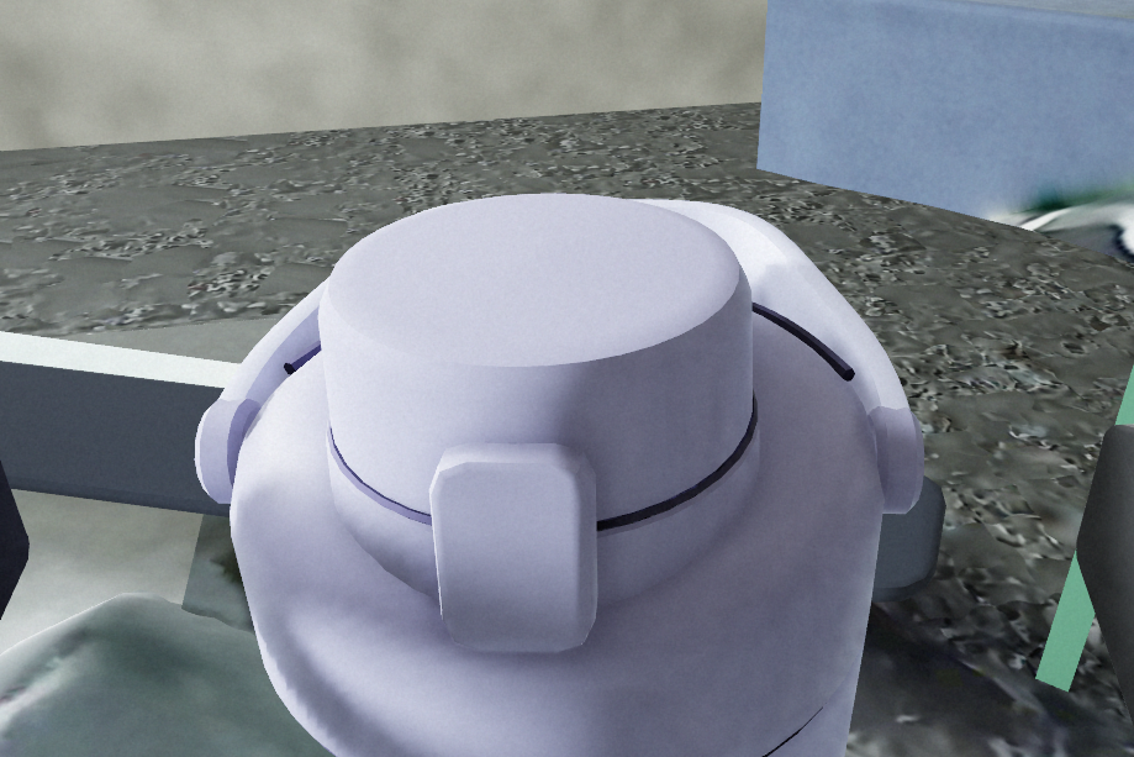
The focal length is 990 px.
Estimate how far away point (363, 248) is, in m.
0.087
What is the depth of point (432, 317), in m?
0.075
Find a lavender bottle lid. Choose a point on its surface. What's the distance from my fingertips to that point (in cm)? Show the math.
Where the fingertips would meet: at (550, 487), depth ~ 9.0 cm
Lavender bottle lid: at (562, 511), depth ~ 7.1 cm
Forward = object depth - fingertip depth = 7.1 - 9.0 = -1.9 cm
Right of the fingertips ~ 0.2 cm
Down from the fingertips ~ 0.0 cm
Total distance = sqrt(forward**2 + right**2 + down**2) = sqrt((-1.9)**2 + 0.2**2 + 0.0**2) = 1.9 cm
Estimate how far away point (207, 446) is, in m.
0.102
